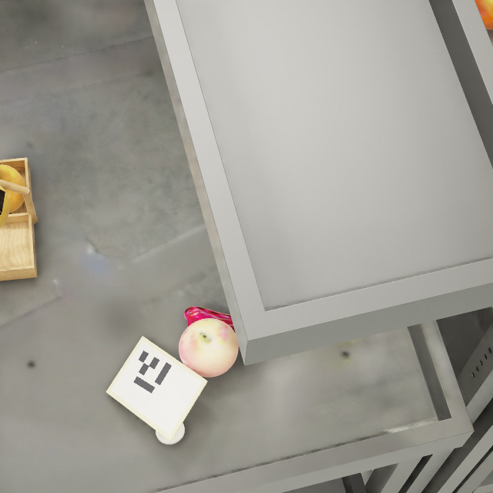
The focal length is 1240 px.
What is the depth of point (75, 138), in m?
1.938
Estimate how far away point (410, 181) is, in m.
1.325
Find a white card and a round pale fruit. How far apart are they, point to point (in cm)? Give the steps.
White card: pixel (148, 395), depth: about 173.4 cm
Round pale fruit: pixel (209, 347), depth: about 173.0 cm
Offset in the image plane: about 11.0 cm
Depth offset = 173.4 - 173.0 = 0.4 cm
Total distance = sqrt(offset in the image plane^2 + depth offset^2) = sqrt(11.0^2 + 0.4^2) = 11.0 cm
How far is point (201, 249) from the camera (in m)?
1.870
